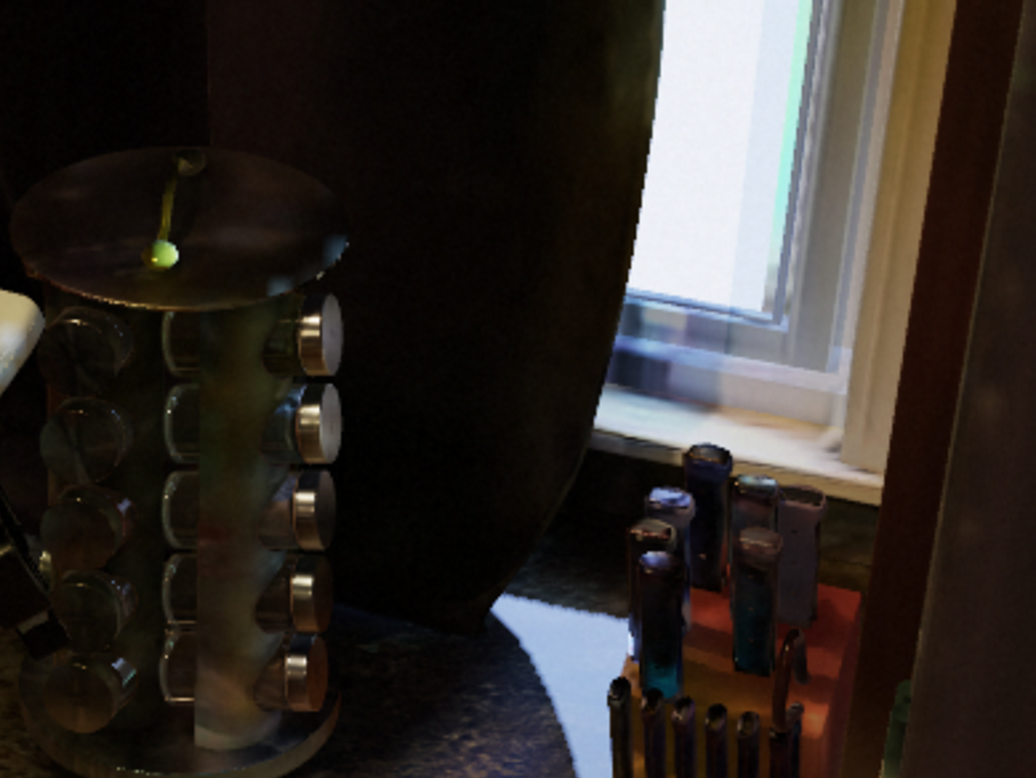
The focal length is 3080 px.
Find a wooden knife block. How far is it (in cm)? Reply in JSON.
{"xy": [691, 752], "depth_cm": 156.6}
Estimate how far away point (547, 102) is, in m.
1.888
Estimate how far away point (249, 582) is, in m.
1.741
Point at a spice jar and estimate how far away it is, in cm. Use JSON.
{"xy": [304, 329], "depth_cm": 165.1}
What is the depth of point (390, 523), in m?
1.987
